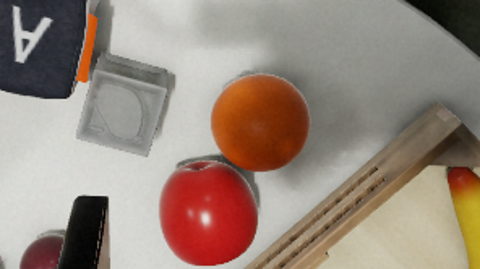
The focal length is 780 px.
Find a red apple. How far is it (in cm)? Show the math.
Location: (218, 234)
Opposite edges: (208, 160), (208, 265)
Size in the image = 265 - 160 = 105 px
Real size ~ 7.8 cm
Distance = focal length * real size / size in the image = 780 * 7.8 / 105 = 57.9 cm
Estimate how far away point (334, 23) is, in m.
0.589
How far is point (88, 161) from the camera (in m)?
0.625
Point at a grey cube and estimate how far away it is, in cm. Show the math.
Location: (125, 104)
Opposite edges: (85, 94), (160, 114)
Size in the image = sqrt((160 - 85)**2 + (114 - 94)**2) = 78 px
Real size ~ 5.4 cm
Distance = focal length * real size / size in the image = 780 * 5.4 / 78 = 54.0 cm
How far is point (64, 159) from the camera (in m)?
0.625
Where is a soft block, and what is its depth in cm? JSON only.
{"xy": [7, 31], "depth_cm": 51.4}
